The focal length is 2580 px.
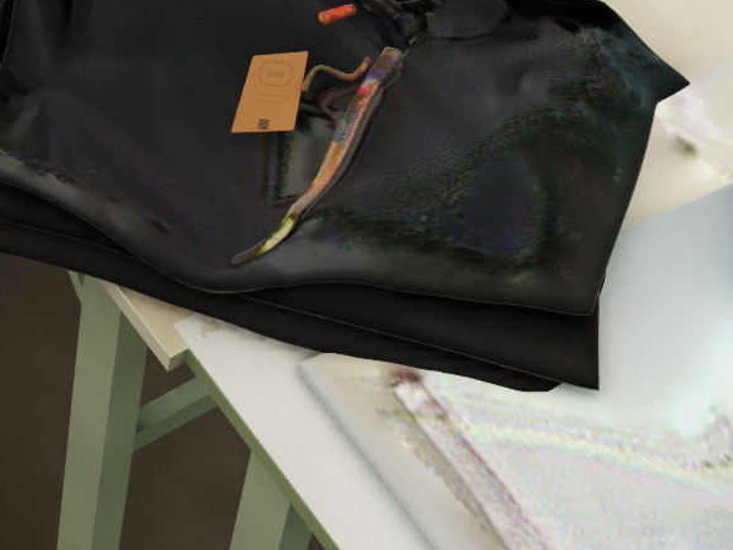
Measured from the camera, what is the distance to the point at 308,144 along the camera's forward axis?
235.5cm

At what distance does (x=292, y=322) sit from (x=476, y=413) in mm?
185

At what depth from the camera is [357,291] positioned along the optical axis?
2302 millimetres

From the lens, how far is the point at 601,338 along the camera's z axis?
2.35 meters

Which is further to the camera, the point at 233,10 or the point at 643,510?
the point at 233,10

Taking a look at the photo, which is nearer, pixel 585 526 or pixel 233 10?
pixel 585 526

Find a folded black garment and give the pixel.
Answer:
(239, 111)

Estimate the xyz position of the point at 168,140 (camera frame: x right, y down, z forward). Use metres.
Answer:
(-0.178, -0.122, 2.333)

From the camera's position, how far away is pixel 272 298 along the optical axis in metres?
2.30

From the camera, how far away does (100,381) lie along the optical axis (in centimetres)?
261.5

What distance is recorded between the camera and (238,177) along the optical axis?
233.5 centimetres

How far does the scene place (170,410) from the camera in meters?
2.79

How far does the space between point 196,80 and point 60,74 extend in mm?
124

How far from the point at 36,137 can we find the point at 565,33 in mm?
508

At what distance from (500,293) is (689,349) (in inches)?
7.58

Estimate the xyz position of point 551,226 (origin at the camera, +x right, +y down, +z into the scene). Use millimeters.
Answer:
(165, -43, 2302)

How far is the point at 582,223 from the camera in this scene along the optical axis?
7.596ft
